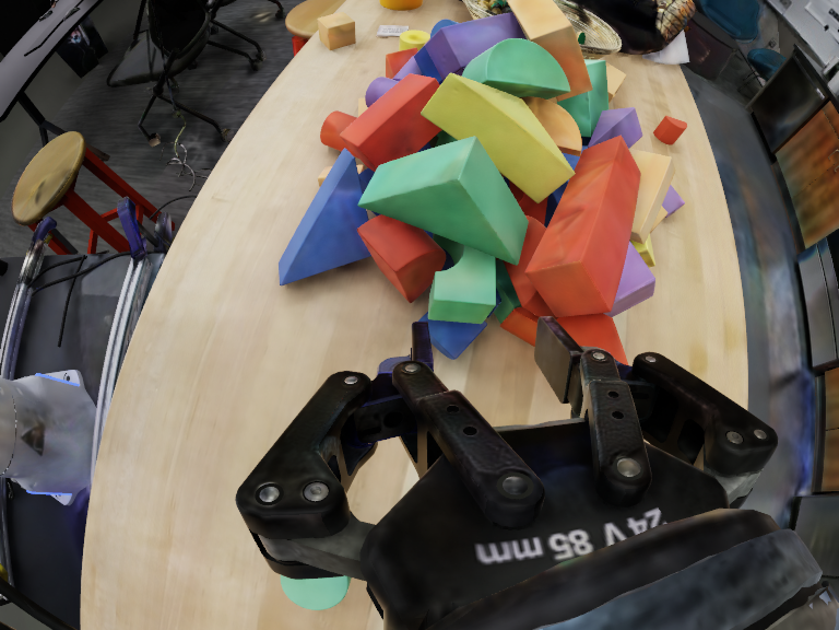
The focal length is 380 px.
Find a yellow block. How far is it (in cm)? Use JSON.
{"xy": [529, 142], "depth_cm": 22.1}
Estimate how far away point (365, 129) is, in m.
0.24
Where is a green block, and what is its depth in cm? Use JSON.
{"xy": [470, 289], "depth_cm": 21.9}
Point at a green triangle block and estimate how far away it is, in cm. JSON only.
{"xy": [440, 203], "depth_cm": 19.7}
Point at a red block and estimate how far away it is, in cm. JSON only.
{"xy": [411, 273], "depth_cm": 23.2}
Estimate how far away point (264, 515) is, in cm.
6.3
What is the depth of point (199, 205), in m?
0.31
